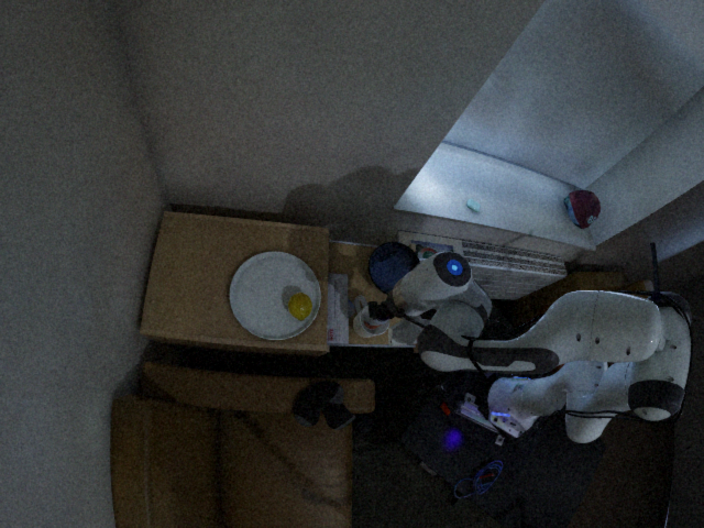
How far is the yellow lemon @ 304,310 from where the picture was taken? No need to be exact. ~85 cm
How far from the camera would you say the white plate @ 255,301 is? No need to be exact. ~88 cm
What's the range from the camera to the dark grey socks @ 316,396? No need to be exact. ~83 cm
